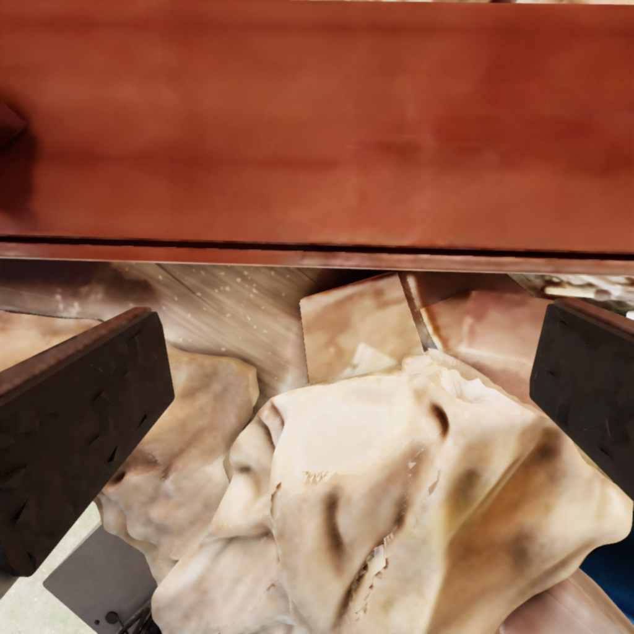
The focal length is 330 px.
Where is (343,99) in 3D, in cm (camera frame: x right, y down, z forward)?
(1.3, -10.1, 15.3)

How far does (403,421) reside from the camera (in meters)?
0.12

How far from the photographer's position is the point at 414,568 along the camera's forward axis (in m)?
0.11

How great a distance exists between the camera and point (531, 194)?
0.507ft

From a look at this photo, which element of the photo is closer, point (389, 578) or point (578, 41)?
point (389, 578)

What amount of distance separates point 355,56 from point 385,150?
1.74 inches

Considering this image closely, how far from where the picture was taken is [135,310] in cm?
7.5

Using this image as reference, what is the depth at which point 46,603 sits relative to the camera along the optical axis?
3.575 ft

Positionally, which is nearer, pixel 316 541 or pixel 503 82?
pixel 316 541

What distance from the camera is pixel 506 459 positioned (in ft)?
0.35

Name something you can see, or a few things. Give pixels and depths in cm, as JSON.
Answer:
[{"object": "light brown block", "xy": [372, 341], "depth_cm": 18.5}]

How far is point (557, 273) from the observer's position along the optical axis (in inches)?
6.23

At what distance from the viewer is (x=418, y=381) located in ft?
0.45

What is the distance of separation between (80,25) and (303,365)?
20.4 cm

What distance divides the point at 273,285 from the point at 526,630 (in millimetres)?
208

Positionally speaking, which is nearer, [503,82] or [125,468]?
[503,82]

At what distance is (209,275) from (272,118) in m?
0.10

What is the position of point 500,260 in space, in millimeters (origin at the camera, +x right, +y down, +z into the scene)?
(88, -27, 158)
